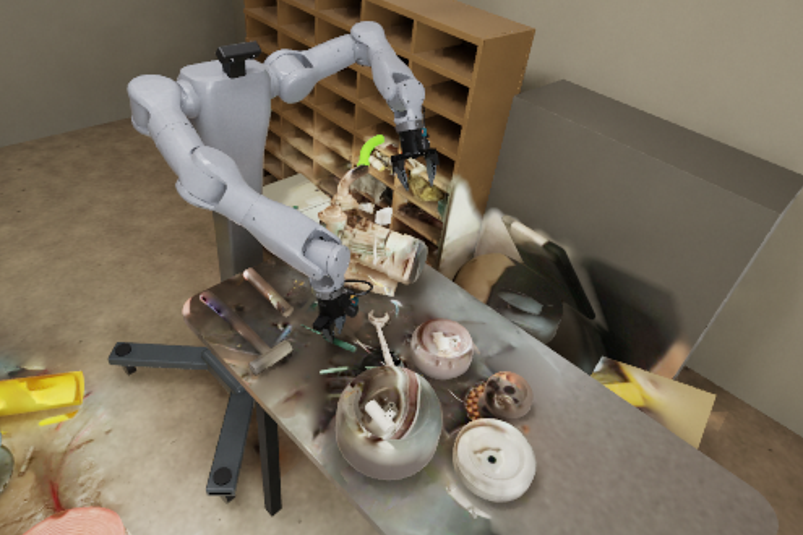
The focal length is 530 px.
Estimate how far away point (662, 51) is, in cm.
206.6
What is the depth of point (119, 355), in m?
2.00
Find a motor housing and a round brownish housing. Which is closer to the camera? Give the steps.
Motor housing: at (398, 420), depth ≈ 108.8 cm
Round brownish housing: at (429, 354), depth ≈ 127.2 cm
Comparison: 108.8 < 127.2
Closer to the camera: motor housing
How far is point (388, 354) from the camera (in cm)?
134.3
